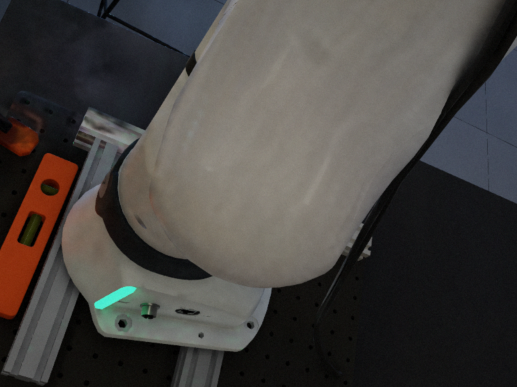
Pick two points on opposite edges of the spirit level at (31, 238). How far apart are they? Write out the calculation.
Real span ~ 3.6 cm
Edges: (9, 229), (45, 244)
Span in pixels = sqrt((45 - 9)**2 + (244 - 229)**2) = 39 px
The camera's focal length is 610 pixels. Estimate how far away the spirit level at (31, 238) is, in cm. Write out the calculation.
Distance = focal length * real span / span in pixels = 610 * 3.6 / 39 = 56.3 cm
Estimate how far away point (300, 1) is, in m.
0.235
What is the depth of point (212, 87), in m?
0.262
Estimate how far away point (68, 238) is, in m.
0.571
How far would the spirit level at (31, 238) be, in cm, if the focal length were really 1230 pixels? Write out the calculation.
Distance = focal length * real span / span in pixels = 1230 * 3.6 / 39 = 113.5 cm
